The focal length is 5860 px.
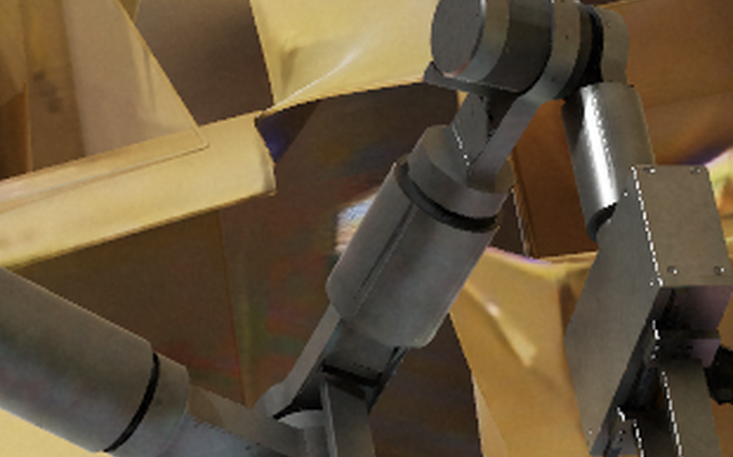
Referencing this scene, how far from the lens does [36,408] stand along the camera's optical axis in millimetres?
3370

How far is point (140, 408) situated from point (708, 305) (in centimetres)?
37.4

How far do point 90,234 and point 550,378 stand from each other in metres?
0.557

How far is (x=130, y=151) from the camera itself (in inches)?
186.69

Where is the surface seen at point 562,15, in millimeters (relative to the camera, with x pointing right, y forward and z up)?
(112, 3342, 122)

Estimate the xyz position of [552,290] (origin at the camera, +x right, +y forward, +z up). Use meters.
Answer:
(0.133, 4.199, -0.045)

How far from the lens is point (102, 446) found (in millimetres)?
3393

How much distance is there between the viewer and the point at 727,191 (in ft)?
14.792

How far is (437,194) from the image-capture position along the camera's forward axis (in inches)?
133.58

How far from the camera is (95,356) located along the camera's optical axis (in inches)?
132.66

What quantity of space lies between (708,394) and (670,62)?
1411 millimetres

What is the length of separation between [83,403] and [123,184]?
1336 millimetres

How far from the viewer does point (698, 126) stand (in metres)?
4.590

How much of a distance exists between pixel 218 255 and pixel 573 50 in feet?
4.806

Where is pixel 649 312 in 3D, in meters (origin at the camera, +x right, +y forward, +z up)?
(0.155, 3.207, -0.046)

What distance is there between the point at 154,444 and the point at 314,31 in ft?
4.774

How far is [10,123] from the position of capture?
194.34 inches

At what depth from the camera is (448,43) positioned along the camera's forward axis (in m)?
3.344
